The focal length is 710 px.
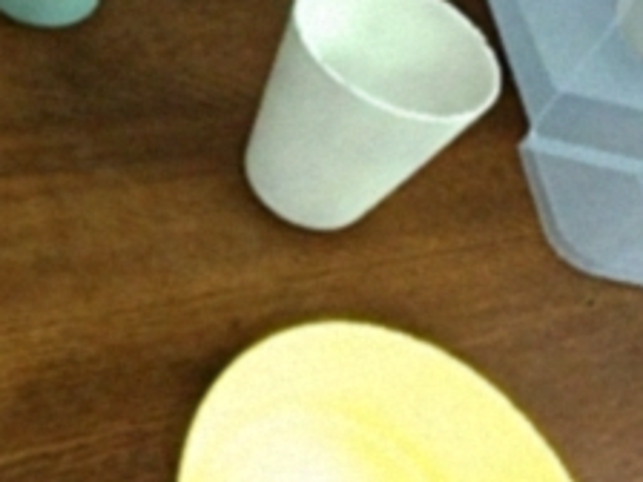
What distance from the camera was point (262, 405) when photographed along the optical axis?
247 millimetres

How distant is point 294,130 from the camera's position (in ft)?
0.87

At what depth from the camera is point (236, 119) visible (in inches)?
13.05

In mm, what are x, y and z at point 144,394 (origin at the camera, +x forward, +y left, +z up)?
(242, 61, -52)

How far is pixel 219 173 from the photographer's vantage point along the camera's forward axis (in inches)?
12.17

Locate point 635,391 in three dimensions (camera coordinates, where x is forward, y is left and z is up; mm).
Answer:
(338, -117, -58)

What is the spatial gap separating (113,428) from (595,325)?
0.708ft

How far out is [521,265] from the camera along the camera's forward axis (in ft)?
1.16

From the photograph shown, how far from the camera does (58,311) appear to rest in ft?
0.80

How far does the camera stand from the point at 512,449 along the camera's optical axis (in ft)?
0.81

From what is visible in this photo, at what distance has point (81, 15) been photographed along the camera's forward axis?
31.5 cm

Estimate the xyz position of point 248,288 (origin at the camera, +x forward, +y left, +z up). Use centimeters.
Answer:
(28.4, 3.1, -1.8)

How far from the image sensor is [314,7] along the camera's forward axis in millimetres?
278
